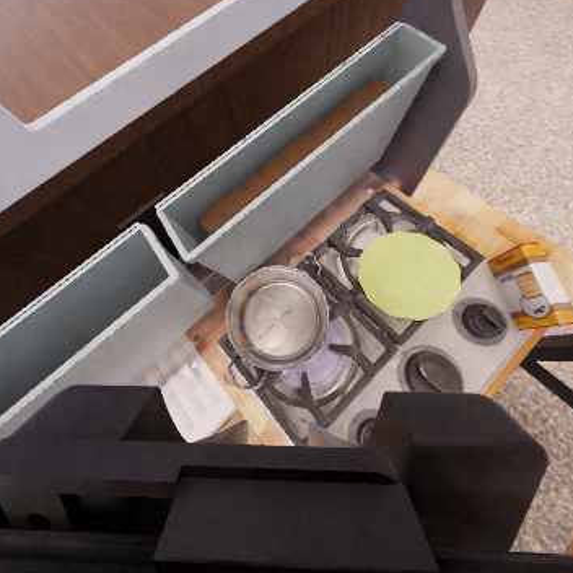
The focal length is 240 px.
Measured in 3D, the distance from the green plate @ (422, 280) to point (202, 165) is 0.307 metres.
The 3D distance between the stove knob @ (479, 328) and the silver metal pot @ (271, 308) comes to 0.204 metres.
The green plate @ (422, 280) is at a depth of 0.262 metres.
The z-distance from the camera to point (332, 54) is 0.335 metres.
The 3D distance between point (482, 38) and point (502, 31) comes to 0.097 metres.
The silver metal pot @ (271, 308) appears at a camera distance of 0.266 metres.
For the stove knob @ (479, 328) versus point (323, 235), closer to the camera is the stove knob @ (479, 328).
Comparing how far point (482, 38) and point (202, 165) are from the camera, the farther is point (482, 38).
